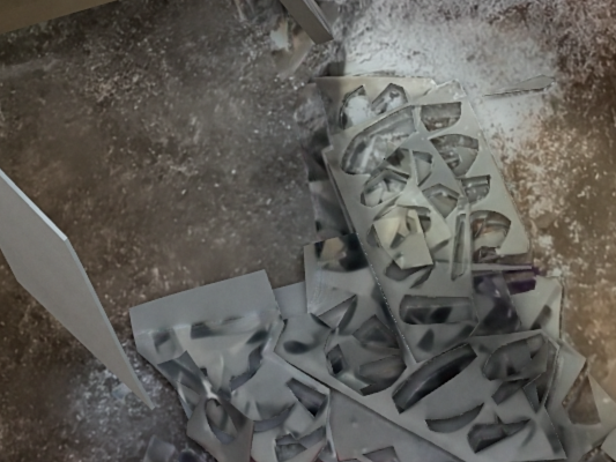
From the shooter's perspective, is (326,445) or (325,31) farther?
(325,31)

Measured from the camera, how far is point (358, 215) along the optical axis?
92.27 inches

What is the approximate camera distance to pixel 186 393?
2.294 m

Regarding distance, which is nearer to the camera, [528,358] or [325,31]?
[528,358]

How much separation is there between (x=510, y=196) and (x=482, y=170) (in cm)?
5.2

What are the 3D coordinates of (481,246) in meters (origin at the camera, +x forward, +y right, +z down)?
(2.323, 0.224, 0.020)

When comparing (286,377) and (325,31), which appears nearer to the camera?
(286,377)

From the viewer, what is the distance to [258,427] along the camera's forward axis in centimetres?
227.2

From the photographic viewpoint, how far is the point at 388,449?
7.343 ft

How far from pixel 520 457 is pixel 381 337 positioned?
23.6cm

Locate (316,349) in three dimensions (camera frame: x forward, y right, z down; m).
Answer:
(2.285, 0.010, 0.150)

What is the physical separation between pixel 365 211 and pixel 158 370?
1.106 ft

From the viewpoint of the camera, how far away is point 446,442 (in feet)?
7.273

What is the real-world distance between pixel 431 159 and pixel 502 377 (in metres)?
0.312

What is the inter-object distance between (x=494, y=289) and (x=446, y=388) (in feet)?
0.484

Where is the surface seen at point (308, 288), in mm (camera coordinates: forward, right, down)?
(2317, 0, 74)

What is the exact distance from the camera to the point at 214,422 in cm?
227.7

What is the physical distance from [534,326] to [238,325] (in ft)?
1.237

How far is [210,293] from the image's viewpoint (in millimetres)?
2327

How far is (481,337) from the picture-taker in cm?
225.6

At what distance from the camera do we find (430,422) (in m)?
2.244
